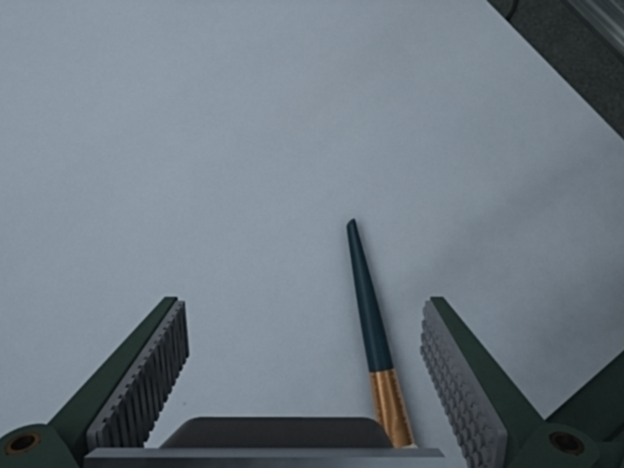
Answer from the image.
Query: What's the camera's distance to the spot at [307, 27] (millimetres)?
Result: About 347mm.
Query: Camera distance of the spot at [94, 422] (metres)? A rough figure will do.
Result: About 0.10m.
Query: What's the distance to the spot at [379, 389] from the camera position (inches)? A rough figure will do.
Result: About 11in.
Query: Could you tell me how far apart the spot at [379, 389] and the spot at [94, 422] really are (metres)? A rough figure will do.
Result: About 0.21m.
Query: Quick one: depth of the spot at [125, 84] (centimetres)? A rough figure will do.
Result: About 34cm.
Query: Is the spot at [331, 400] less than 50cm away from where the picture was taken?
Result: Yes.
